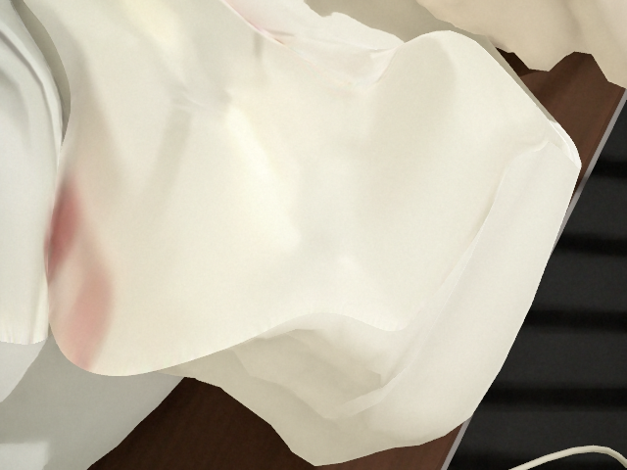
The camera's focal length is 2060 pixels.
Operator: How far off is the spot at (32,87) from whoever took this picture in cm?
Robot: About 58.8cm
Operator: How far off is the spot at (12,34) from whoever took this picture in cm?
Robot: About 60.1cm
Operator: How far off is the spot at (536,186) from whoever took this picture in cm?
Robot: About 67.6cm
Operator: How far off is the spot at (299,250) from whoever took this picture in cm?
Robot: About 59.8cm
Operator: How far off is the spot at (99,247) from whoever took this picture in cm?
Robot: About 59.2cm
